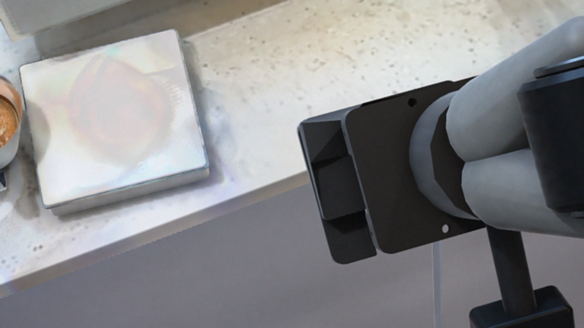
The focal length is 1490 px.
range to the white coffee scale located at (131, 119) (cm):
107.4
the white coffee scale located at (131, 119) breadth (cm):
12.1
